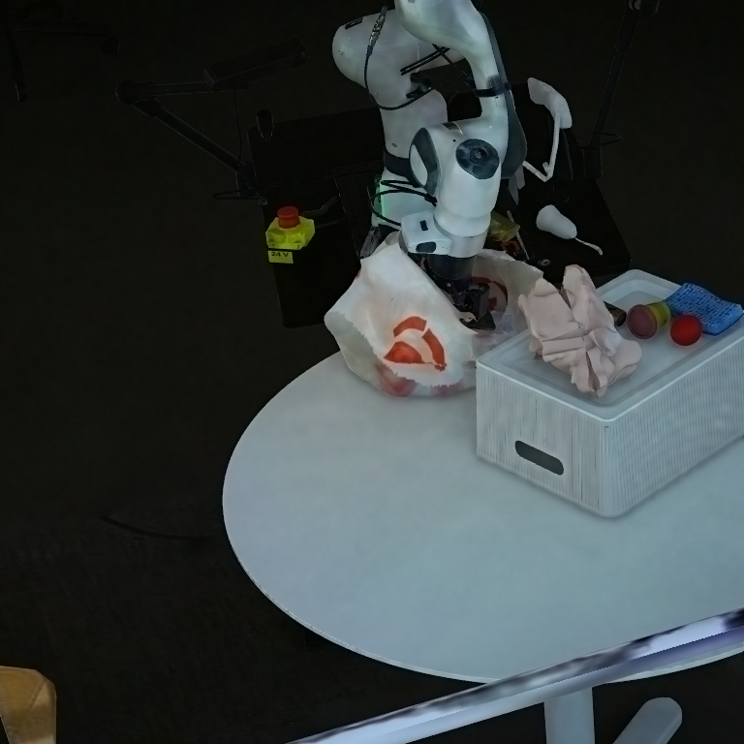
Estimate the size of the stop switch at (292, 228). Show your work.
Physical size ≈ 10.3 cm
Endpoints: (292, 206), (292, 266)
Apparent size = 266 − 206 = 60 px
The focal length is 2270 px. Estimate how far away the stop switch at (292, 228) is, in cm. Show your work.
Distance = focal length × physical size / apparent size = 2270 × 10.3 / 60 = 389.7 cm
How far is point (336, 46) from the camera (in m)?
3.749
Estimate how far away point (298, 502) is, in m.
3.328
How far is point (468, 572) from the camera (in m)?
3.143
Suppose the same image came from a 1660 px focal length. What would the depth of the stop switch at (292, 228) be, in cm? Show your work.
Distance = focal length × physical size / apparent size = 1660 × 10.3 / 60 = 285.0 cm
